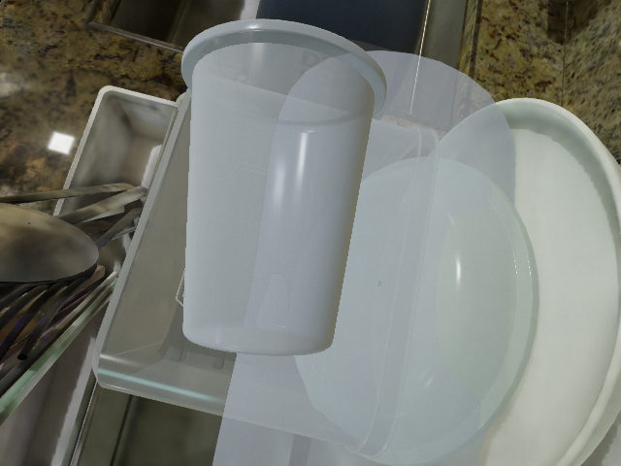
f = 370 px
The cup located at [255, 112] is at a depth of 0.108 m.
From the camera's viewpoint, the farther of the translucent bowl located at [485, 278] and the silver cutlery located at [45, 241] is the translucent bowl.
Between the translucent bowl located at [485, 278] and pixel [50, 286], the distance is 0.170 m.
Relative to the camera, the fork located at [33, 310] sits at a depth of 0.106 m.
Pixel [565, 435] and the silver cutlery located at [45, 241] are 0.192 m apart.
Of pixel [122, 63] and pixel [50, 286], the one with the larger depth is pixel [122, 63].
